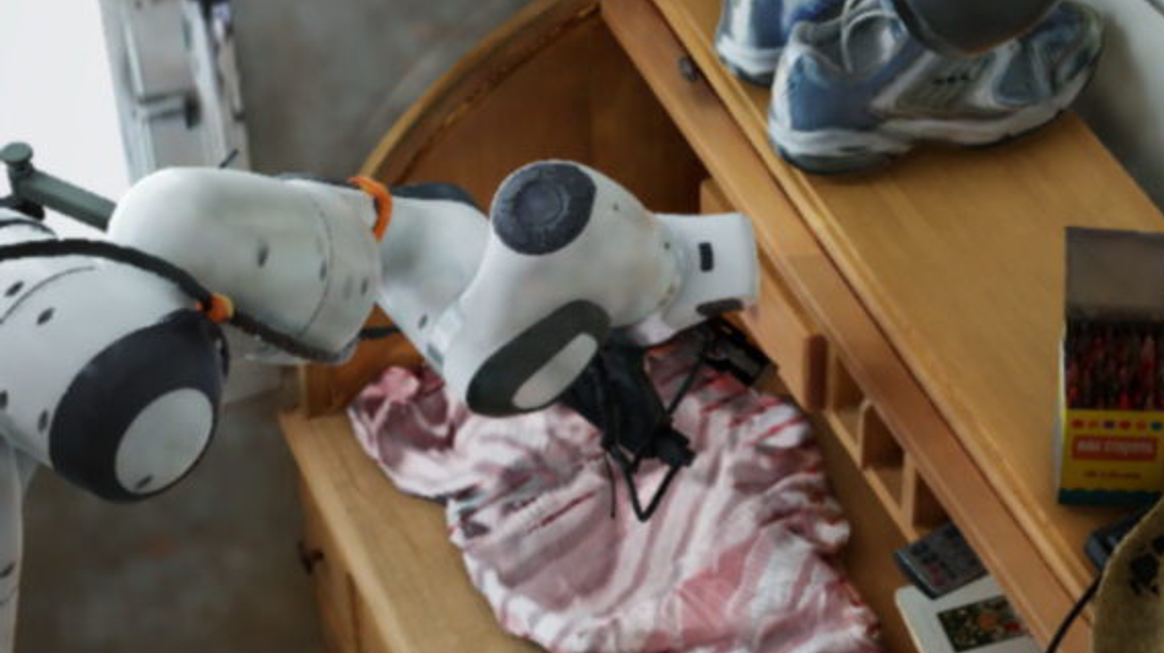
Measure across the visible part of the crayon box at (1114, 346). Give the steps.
Physical span ~ 18.7 cm
Opposite edges: (1109, 505), (1119, 228)
Apparent span = sqrt((1119 - 1109)**2 + (505 - 228)**2) = 277 px
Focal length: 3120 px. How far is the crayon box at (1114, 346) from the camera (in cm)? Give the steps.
Distance = focal length * physical span / apparent span = 3120 * 18.7 / 277 = 210.6 cm
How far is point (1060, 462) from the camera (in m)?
2.001
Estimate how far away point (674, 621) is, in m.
2.474
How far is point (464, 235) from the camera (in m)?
2.113
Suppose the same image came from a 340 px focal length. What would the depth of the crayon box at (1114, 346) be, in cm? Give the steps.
Distance = focal length * physical span / apparent span = 340 * 18.7 / 277 = 23.0 cm
